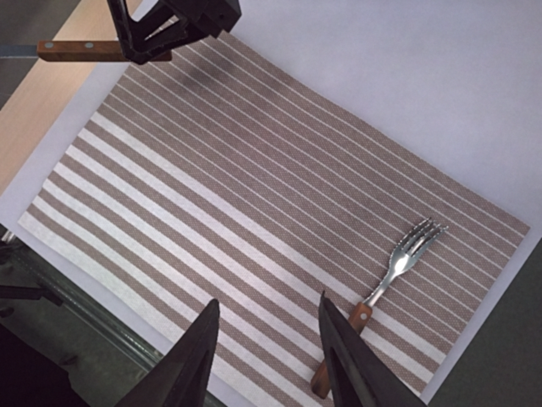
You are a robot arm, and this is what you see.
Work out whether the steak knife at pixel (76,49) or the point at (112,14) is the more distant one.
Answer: Given the steak knife at pixel (76,49) and the point at (112,14), the farther one from the lens is the steak knife at pixel (76,49).
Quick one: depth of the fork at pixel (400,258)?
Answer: The depth of the fork at pixel (400,258) is 18.0 centimetres.
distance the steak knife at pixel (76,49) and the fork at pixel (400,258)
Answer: The steak knife at pixel (76,49) and the fork at pixel (400,258) are 33.7 centimetres apart.
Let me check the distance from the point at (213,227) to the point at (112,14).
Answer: The distance separating the point at (213,227) and the point at (112,14) is roughly 17.2 centimetres.
